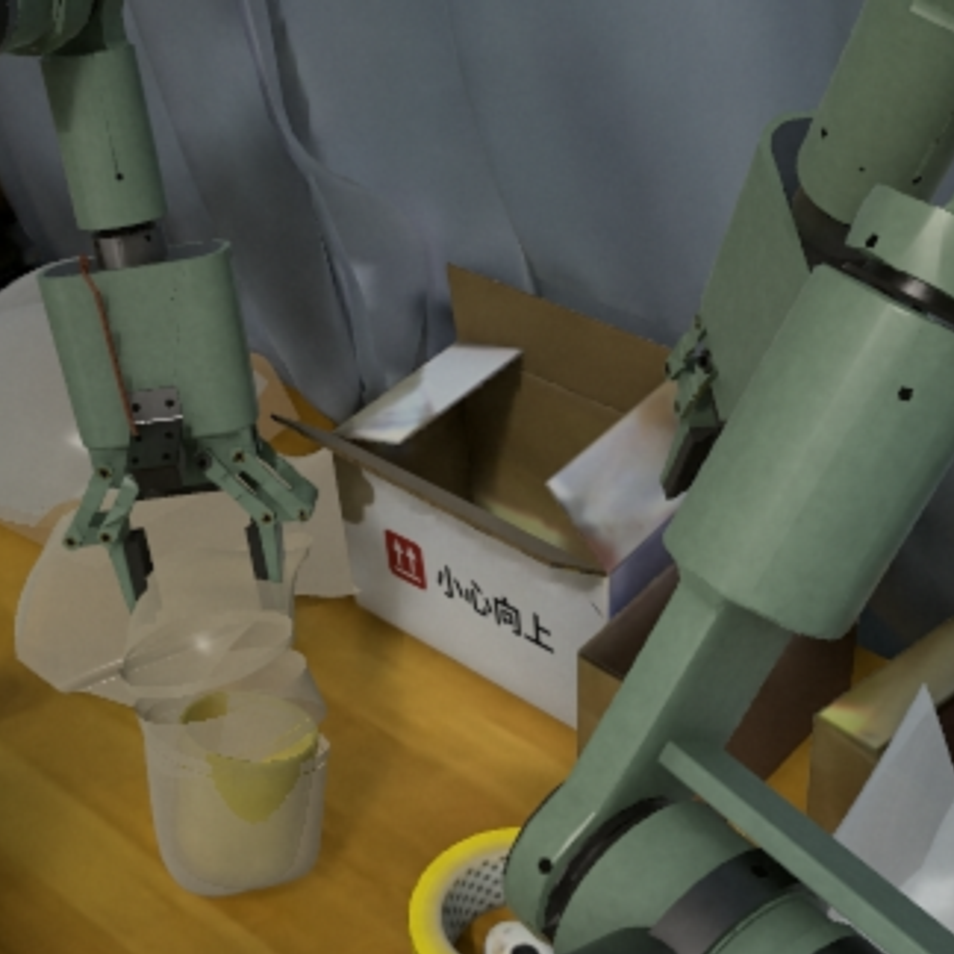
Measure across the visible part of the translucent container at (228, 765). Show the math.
Physical size ~ 19.2 cm
Endpoints: (209, 547), (240, 891)
Size in the image = sqrt((240 - 209)**2 + (891 - 547)**2) = 345 px
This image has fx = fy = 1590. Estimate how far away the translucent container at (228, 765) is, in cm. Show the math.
Distance = focal length * physical size / size in the image = 1590 * 19.2 / 345 = 88.5 cm
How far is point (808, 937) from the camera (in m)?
0.445
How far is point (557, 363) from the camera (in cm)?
100.1
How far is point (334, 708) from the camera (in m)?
1.030
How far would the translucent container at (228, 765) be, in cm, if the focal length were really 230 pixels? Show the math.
Distance = focal length * physical size / size in the image = 230 * 19.2 / 345 = 12.8 cm
